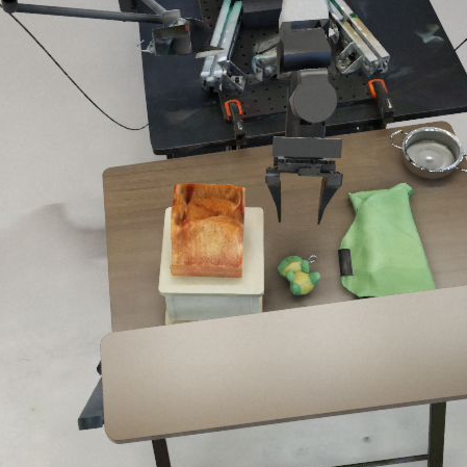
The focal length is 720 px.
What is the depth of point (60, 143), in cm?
231.5
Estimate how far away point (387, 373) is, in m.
0.896
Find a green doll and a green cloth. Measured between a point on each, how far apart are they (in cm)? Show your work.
Green doll: at (294, 264), depth ≈ 110.7 cm
Green cloth: at (377, 252), depth ≈ 111.4 cm
Difference in the image plane ≈ 13.0 cm
Depth difference = 111.4 - 110.7 = 0.7 cm
Straight-line distance = sqrt(difference in the image plane^2 + depth difference^2) = sqrt(13.0^2 + 0.7^2) = 13.0 cm
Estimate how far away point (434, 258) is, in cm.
112.7
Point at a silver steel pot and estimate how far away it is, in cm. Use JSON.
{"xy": [438, 146], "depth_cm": 125.1}
